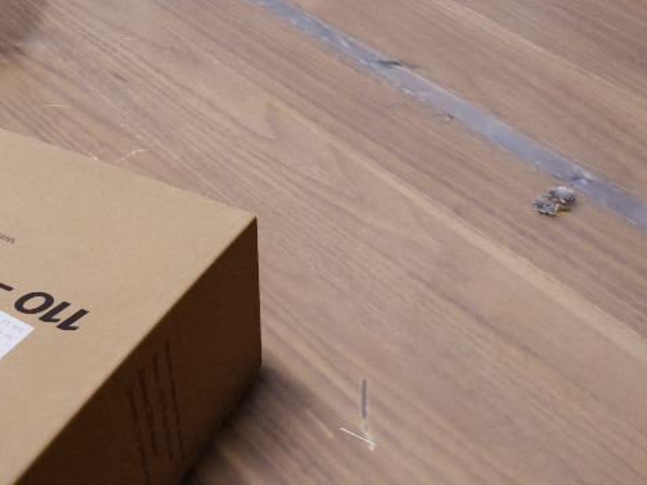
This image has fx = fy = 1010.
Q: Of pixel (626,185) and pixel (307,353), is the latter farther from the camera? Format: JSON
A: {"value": false}
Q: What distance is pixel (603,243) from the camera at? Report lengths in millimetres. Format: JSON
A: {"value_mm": 513}
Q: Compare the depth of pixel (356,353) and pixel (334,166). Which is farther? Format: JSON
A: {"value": "pixel (334,166)"}
